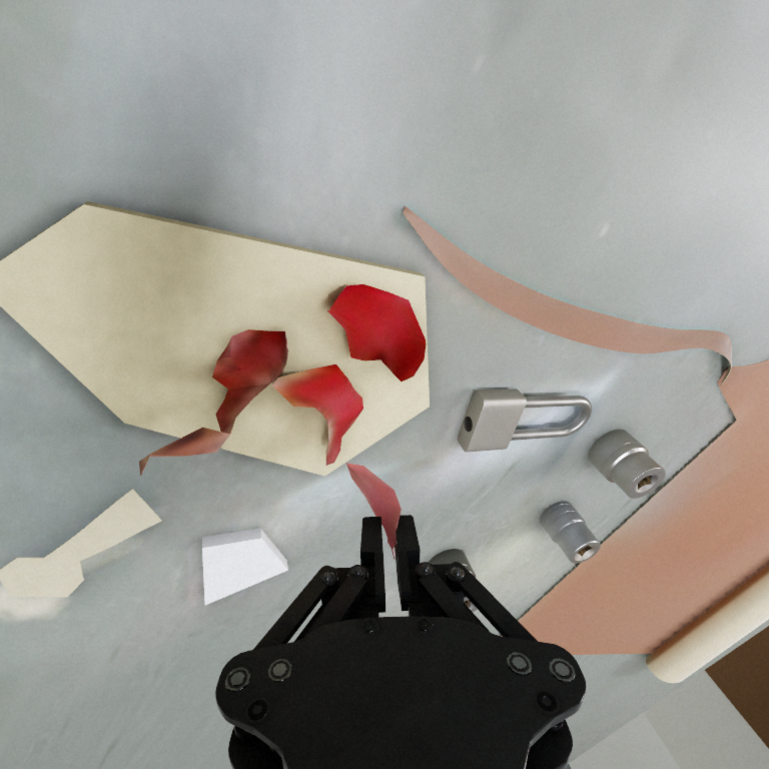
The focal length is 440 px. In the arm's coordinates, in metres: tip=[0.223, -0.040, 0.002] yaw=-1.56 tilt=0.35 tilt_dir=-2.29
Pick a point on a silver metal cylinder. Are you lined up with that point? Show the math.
Silver metal cylinder: pixel (569, 531)
Going straight down, the gripper lands at: (336, 391)
Offset right in the image ≈ 0.205 m
Offset up in the image ≈ -0.181 m
Image right, in the arm's axes = (cos(yaw), sin(yaw)) = (cos(-1.56), sin(-1.56)) = (0.011, -1.000)
Image up, in the arm's axes = (-sin(yaw), cos(yaw)) = (1.000, 0.011)
Move = offset right × image right + offset up × image up = 0.205 × (0.011, -1.000) + (-0.181) × (1.000, 0.011) = (-0.179, -0.207) m
Target = tip + move = (0.223, -0.040) + (-0.179, -0.207) = (0.044, -0.247) m
Distance to move = √((-0.179)² + (-0.207)²) = 0.274 m
Lined up (within 0.02 m)? 0.274 ≥ 0.02, so no
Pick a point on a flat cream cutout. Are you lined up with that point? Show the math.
Flat cream cutout: pixel (47, 574)
Going straight down, the gripper lands at: (336, 391)
Offset right in the image ≈ -0.194 m
Offset up in the image ≈ -0.124 m
Image right, in the arm's axes = (cos(yaw), sin(yaw)) = (cos(-1.56), sin(-1.56)) = (0.011, -1.000)
Image up, in the arm's axes = (-sin(yaw), cos(yaw)) = (1.000, 0.011)
Move = offset right × image right + offset up × image up = -0.194 × (0.011, -1.000) + (-0.124) × (1.000, 0.011) = (-0.126, 0.193) m
Target = tip + move = (0.223, -0.040) + (-0.126, 0.193) = (0.097, 0.153) m
Distance to move = √((-0.126)² + 0.193²) = 0.230 m
Lined up (within 0.02 m)? 0.230 ≥ 0.02, so no
